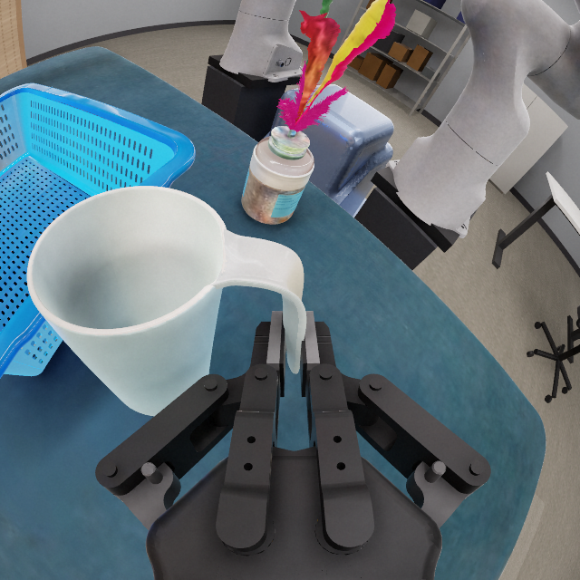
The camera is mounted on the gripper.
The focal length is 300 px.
Which of these is closer to the viewer: the clear jar seen at <256, 197> or the spot at <329, 402>?
=> The spot at <329, 402>.
For this image, determine the depth of the blue basket seen at <162, 171>.
=> 20.1 cm.
How much further from the camera does the spot at <296, 133> appear to be than the colorful feather toy seen at <365, 29>?
=> 13.7 cm.
The spot at <212, 434> and the white cup seen at <151, 252>: which of them is farther from the lens?
=> The white cup seen at <151, 252>.
Guess how far the spot at <367, 271> is from the lens.
=> 35.9 cm.
closer to camera: the spot at <67, 121> or the spot at <24, 155>?
=> The spot at <67, 121>.
From the camera, how far is the spot at <286, 182>?
=> 28.8 cm.
